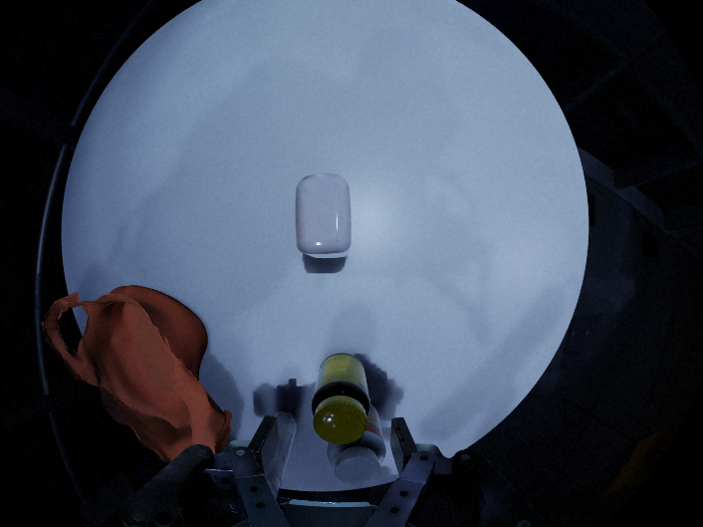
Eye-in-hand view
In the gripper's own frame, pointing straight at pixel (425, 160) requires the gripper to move up.
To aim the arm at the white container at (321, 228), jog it 0.4 inches left and 5.0 inches up.
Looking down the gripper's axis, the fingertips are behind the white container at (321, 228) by 1.4 inches.
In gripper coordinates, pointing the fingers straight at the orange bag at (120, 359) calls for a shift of 11.9 inches left and 1.4 inches down.
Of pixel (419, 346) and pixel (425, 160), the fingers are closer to pixel (419, 346).
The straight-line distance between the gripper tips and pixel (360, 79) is 14.4 inches.
